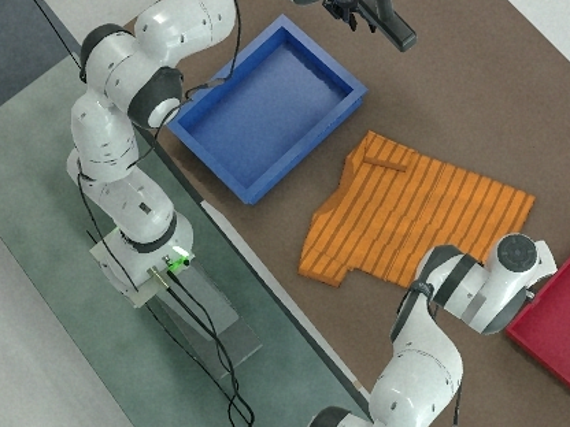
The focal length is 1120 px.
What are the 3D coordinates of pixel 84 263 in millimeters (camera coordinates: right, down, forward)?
(-589, 147, 3309)

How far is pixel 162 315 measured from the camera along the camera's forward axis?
321.3cm

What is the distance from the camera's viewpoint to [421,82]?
98.05 inches

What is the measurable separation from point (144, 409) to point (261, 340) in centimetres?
37.6

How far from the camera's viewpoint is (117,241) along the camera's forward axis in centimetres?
249.5

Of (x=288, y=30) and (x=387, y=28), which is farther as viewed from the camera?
(x=288, y=30)

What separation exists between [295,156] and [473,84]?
43.4cm

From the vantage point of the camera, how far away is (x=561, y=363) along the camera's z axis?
222.7cm

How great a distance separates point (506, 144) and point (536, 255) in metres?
0.587

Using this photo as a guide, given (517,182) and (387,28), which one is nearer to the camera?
(387,28)

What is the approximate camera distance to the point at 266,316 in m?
3.157

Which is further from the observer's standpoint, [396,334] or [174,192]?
[174,192]

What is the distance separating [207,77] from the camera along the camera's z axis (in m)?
2.589

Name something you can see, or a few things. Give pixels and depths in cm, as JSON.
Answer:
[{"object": "tub", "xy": [267, 86], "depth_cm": 254.9}]

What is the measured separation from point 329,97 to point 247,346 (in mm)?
896

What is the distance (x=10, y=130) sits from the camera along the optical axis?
11.490 feet

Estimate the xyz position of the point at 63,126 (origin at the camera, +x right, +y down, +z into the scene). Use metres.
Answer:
(-0.681, -0.268, 3.474)

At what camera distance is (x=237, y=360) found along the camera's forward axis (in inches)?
122.28
